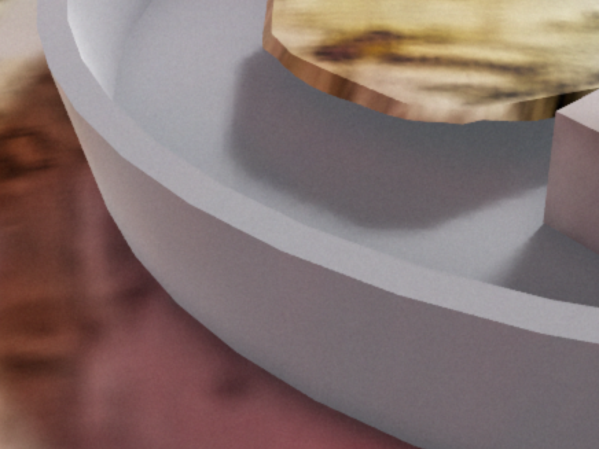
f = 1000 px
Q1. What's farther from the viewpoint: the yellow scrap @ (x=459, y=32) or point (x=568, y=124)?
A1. the yellow scrap @ (x=459, y=32)

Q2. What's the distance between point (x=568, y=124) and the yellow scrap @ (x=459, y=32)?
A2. 3.2 centimeters

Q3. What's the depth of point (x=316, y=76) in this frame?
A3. 12.5 centimeters

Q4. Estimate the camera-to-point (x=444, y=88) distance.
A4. 12.1 centimeters

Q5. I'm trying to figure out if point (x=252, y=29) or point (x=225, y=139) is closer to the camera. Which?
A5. point (x=225, y=139)

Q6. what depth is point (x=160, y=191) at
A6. 9.8 centimeters

